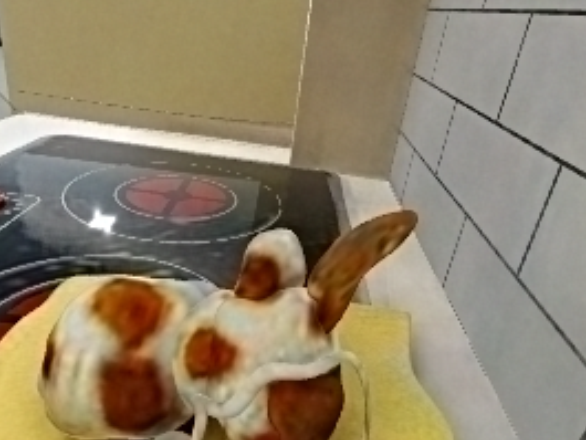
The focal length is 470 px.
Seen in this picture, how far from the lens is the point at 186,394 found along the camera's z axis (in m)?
0.09

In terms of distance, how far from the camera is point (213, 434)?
102 mm

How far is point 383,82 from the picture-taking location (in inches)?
12.12

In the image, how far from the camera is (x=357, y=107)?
0.32 m

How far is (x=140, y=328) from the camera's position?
87 mm

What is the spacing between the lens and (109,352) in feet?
0.28

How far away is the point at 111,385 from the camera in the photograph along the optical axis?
84 millimetres

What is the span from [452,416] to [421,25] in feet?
0.79

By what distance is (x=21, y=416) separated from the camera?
0.329 feet

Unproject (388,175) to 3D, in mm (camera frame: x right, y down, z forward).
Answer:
(68, -28, 331)

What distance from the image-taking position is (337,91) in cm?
31.2

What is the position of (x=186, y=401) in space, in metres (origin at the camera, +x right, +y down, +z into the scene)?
(-0.021, 0.036, 0.090)

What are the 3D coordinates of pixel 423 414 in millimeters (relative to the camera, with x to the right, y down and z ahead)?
(34, 51, 115)
